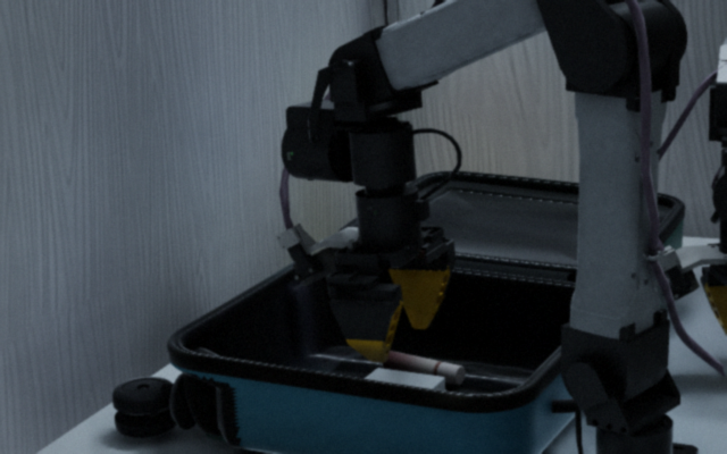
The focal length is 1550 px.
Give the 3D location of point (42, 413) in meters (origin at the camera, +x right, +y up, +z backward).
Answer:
(-0.316, -0.184, -1.531)

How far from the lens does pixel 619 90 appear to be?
117.4cm

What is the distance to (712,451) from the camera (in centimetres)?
138.5

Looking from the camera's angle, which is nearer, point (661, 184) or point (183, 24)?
point (183, 24)

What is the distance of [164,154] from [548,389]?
22.32 inches

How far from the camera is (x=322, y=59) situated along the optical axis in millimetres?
2078

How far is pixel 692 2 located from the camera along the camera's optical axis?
2.029 m

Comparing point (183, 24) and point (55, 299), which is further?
point (183, 24)

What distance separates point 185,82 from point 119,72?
14.0 centimetres

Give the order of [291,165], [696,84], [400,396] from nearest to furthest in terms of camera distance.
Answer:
[400,396] < [291,165] < [696,84]

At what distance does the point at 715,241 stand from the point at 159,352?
29.86 inches

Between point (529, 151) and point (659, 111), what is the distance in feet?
3.174

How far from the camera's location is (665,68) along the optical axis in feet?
3.945

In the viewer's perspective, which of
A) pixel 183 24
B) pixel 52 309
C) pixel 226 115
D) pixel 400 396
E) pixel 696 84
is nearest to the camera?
pixel 400 396

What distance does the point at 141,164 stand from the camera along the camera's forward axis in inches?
65.67

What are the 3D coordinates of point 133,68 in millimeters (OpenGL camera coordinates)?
(-242, 167, -1638)

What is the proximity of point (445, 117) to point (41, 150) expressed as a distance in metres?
0.839

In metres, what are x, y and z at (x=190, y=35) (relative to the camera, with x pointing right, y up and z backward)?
(-0.194, 0.215, -1.744)

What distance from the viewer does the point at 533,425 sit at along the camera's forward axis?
1.328m

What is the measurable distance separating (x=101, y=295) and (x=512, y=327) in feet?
1.402

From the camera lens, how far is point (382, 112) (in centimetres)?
135.1

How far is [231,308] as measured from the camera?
152.2cm
